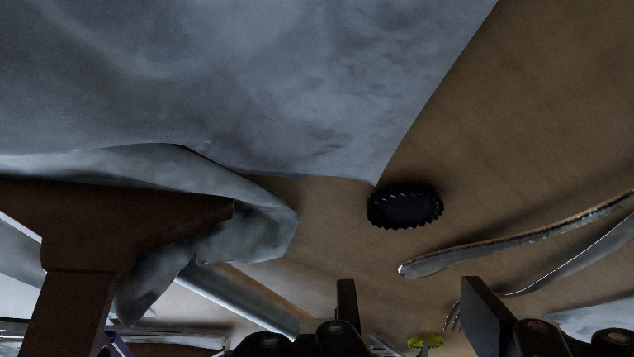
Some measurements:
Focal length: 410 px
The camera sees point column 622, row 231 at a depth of 19.7 centimeters.
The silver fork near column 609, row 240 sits 20.1 centimeters from the camera.
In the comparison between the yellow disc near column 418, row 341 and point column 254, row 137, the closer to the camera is point column 254, row 137.
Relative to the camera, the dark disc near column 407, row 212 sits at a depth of 17.8 centimeters.
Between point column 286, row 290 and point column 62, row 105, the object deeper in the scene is point column 286, row 290.
